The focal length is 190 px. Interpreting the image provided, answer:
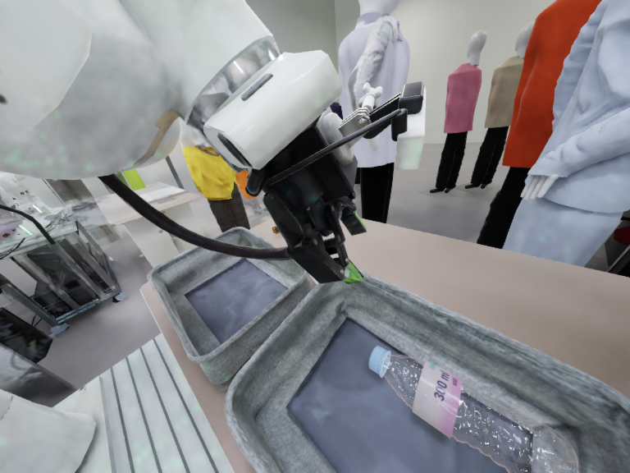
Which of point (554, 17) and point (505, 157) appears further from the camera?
point (505, 157)

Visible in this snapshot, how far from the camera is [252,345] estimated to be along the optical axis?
293 millimetres

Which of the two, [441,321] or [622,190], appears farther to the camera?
[622,190]

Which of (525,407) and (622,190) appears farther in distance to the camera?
(622,190)

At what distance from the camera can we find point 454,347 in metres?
0.252

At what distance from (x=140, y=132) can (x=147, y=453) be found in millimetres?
521

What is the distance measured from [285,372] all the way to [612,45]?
1107mm

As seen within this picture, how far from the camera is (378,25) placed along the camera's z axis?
0.627 m

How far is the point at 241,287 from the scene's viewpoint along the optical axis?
17.40 inches

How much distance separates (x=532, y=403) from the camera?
0.212 metres

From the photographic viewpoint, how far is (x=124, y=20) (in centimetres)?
8.9

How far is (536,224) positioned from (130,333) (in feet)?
7.905

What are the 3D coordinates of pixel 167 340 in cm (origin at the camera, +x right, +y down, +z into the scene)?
(-27.0, 19.0, 35.4)

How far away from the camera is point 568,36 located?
76.5 cm

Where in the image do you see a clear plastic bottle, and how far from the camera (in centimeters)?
[531,443], 15.9 centimeters

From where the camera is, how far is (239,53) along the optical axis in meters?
0.111

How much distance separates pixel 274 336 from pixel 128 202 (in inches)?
10.26

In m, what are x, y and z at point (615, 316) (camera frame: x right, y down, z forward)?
(0.464, 0.124, 0.298)
